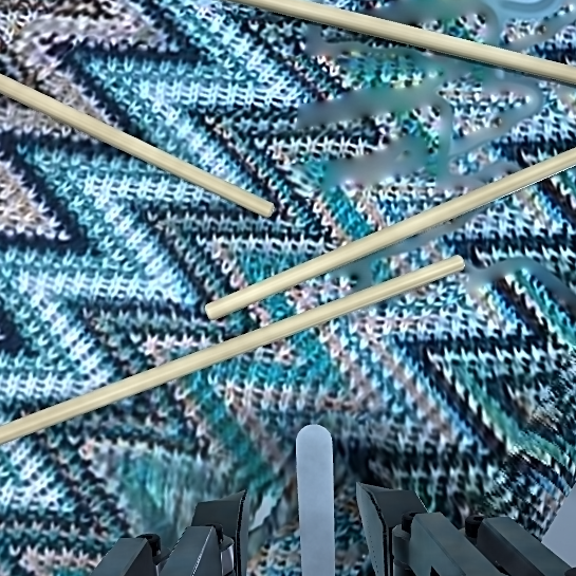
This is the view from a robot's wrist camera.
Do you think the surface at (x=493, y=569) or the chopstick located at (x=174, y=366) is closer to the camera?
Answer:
The surface at (x=493, y=569).
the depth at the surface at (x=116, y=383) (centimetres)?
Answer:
27 centimetres.
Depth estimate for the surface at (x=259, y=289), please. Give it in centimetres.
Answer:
27 centimetres.
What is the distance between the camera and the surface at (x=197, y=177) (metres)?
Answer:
0.28 metres.
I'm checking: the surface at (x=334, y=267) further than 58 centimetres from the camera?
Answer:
No.
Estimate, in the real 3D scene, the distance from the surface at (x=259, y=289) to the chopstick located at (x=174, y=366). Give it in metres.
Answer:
0.04 metres.
